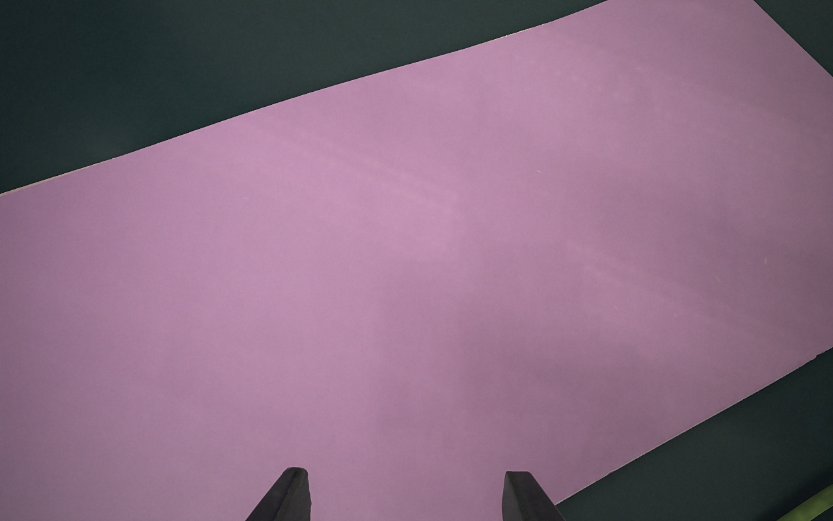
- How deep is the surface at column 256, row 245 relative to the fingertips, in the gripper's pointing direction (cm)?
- approx. 13.8 cm
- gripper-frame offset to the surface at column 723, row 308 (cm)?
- right 16.8 cm, down 3.0 cm and forward 12.6 cm
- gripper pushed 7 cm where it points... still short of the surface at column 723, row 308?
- yep
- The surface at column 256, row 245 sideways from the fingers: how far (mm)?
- left 78 mm
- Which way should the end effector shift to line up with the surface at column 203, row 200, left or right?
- left
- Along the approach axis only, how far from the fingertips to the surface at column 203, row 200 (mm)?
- approx. 156 mm
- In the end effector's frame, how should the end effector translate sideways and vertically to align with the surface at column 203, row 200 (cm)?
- left 10.9 cm and up 2.2 cm
